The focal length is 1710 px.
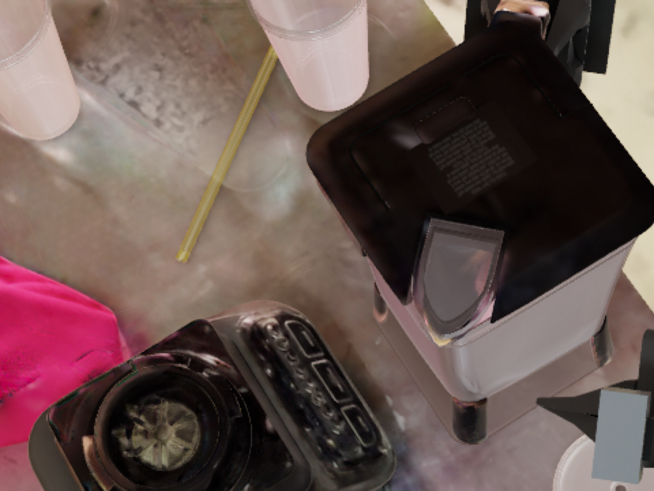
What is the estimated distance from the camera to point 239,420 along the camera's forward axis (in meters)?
1.124

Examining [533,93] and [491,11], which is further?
[491,11]

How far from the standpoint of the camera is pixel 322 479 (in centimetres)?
116.0

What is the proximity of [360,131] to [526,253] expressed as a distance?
0.126m

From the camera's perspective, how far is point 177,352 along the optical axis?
1.152m

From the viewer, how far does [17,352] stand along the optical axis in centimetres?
130.5

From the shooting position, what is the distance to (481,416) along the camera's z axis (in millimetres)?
1191

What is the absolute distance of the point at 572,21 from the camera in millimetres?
1131

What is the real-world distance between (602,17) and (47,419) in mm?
468

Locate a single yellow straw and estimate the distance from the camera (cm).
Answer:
(221,167), 138.8 cm

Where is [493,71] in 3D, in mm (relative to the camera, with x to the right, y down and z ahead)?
(100, -105, 1029)

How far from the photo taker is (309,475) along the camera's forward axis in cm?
115.5

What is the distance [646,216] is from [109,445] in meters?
0.384

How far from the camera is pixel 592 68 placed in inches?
47.08

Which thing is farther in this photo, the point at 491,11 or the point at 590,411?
the point at 491,11

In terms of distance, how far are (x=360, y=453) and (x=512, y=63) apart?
1.007ft

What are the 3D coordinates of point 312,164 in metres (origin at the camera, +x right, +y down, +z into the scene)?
(-0.009, -0.049, 1.026)
